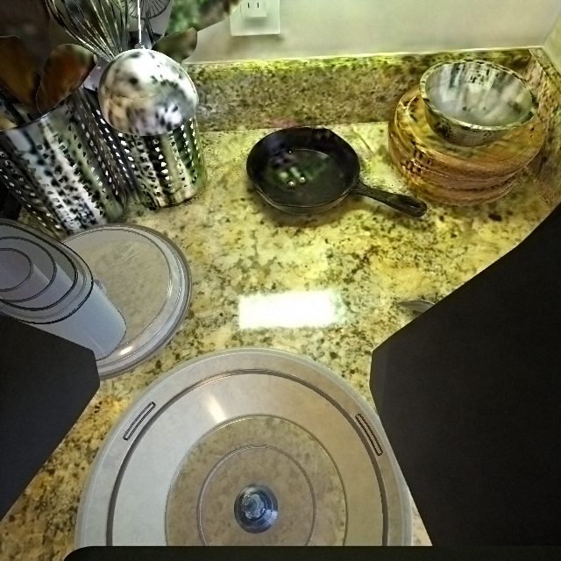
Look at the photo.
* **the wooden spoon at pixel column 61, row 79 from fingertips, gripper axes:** Left 193 millimetres / up 97 millimetres / forward 329 millimetres.
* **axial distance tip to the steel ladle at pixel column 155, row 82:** 274 millimetres.
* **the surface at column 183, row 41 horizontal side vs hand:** Left.
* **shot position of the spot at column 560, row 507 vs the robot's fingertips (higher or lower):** Lower.
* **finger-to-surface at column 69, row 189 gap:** 439 millimetres.
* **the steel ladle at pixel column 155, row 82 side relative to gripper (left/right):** Left.
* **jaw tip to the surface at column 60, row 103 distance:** 410 millimetres.
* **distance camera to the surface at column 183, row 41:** 395 millimetres.
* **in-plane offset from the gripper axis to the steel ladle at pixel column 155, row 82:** Left 90 millimetres / up 90 millimetres.
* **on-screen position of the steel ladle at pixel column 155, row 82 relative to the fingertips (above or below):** Above.
